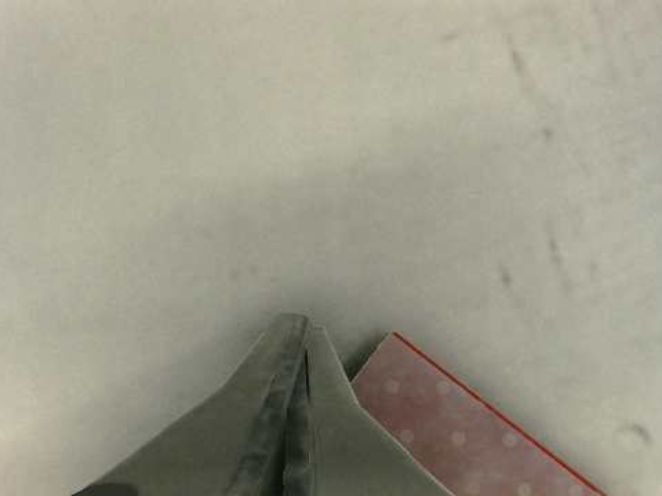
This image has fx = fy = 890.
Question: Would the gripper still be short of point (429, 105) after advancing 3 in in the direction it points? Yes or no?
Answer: no

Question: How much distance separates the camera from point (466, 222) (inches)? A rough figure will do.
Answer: 6 in

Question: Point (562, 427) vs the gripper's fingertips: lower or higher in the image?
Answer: lower

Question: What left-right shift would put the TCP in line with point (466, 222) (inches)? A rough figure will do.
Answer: right: 1 in

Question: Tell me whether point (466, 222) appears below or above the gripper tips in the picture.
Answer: above

